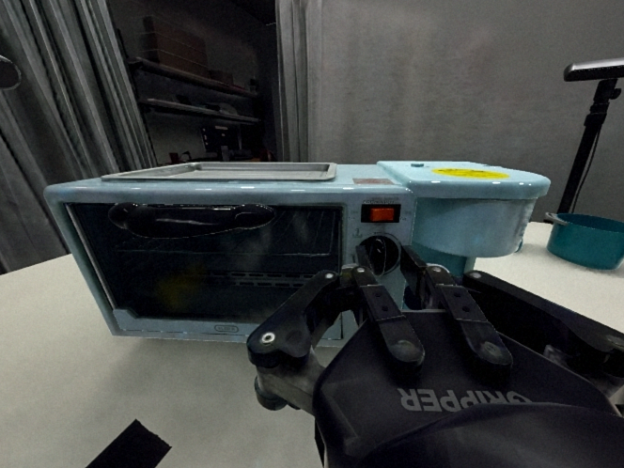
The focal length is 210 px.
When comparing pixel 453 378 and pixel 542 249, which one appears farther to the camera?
pixel 542 249

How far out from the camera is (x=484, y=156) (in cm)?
78.9

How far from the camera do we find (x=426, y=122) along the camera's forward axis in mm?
850

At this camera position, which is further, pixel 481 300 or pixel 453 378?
pixel 481 300

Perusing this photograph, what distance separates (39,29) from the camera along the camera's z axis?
1096 mm

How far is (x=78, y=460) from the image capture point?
0.20m

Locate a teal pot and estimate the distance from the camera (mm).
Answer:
(596, 243), 347 mm

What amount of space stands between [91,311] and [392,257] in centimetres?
44.5

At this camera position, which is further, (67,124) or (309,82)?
(67,124)

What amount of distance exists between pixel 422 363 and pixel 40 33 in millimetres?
1983

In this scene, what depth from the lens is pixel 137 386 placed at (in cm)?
25.3

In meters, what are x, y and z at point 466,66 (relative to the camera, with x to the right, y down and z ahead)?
(0.615, -0.661, 0.711)

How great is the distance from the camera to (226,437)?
0.670 ft

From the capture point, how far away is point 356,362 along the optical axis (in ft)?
0.23

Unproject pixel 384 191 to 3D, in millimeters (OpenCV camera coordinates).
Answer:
(60, -35, 158)

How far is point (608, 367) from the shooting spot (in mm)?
67

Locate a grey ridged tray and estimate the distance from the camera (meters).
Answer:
[314,168], 0.313 meters

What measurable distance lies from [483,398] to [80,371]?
383mm

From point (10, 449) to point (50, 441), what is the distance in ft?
0.09
